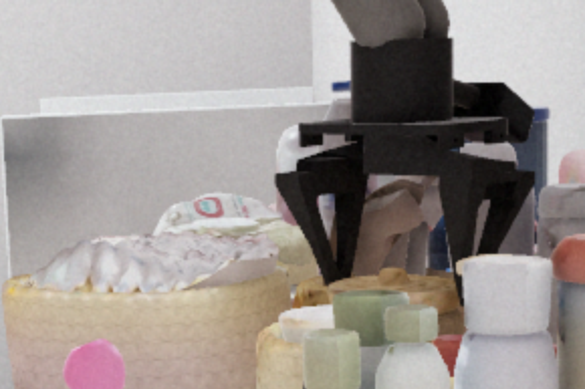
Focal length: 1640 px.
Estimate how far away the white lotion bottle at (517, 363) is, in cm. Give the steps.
Real size: about 4.2 cm
Endpoints: (456, 363), (556, 363)
Apparent size = 556 - 456 = 100 px
Depth = focal length * real size / apparent size = 1640 * 4.2 / 100 = 68.9 cm
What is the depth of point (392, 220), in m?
0.983
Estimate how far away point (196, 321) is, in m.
0.902
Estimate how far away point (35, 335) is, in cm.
92.1
